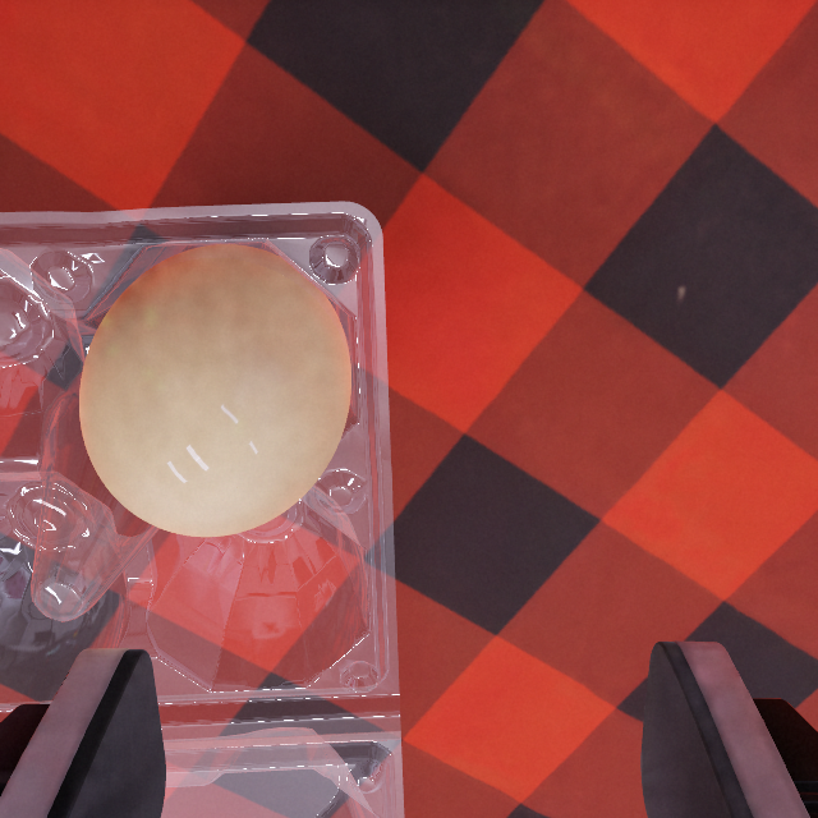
State the lateral offset of the egg at x=233, y=447 with respect to the gripper tips. -> 2.4 cm to the left, roughly.
What's the left-right, up-down, front-back correction to get the jaws on the spot at x=419, y=179? -> 0.3 cm to the right, 4.0 cm up and 10.2 cm forward, gripper frame.
Determine if the end effector, advanced 5.6 cm along its pointing direction, would still be short of the egg at x=233, y=447. (Y/N) -> N.
Is the spot at x=401, y=674 beyond where the jaws end up after a 5 cm advance along their pointing direction? (Y/N) -> Y.
L/R offset to the spot at x=817, y=563 from the tips? -> Looks like 9.9 cm to the right.
vertical offset of the egg at x=233, y=447 from the tool axis in the gripper's own frame? -> 1.3 cm up in the wrist view.
What's the z-distance of the spot at x=817, y=563 from the camera? -> Its depth is about 23.3 cm.
